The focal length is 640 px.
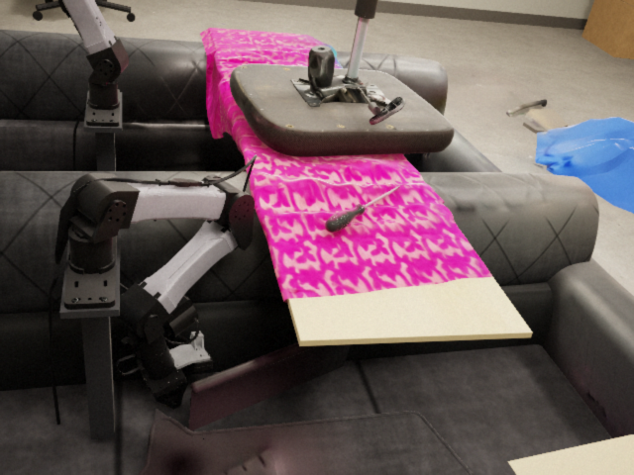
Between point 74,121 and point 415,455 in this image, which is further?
point 74,121

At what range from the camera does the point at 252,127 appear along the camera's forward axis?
57.39 inches

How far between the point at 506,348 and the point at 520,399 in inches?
6.52

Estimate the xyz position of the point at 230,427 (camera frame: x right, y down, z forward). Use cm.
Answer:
(-17.0, 37.3, 125.4)

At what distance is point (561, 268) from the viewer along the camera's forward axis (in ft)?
5.09

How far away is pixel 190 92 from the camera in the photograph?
201.0cm

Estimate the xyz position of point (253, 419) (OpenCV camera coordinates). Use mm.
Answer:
(-128, 364, 1278)

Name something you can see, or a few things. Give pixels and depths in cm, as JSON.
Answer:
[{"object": "dark grey chair seat", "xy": [293, 125], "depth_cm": 138.7}, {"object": "screwdriver", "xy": [344, 218], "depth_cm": 116.8}, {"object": "chair tilt mechanism", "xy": [312, 88], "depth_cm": 156.0}]

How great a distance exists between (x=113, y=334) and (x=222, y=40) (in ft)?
3.83

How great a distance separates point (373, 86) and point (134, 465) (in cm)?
108.9

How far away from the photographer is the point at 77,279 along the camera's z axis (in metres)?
0.95

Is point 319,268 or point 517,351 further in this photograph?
point 517,351

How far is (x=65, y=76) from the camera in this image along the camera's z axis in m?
1.90

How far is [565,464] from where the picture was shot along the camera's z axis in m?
0.77

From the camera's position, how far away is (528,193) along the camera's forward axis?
148.9cm

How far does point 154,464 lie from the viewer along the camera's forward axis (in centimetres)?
114.5

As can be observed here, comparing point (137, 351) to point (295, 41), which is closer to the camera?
point (137, 351)

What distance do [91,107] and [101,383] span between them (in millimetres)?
666
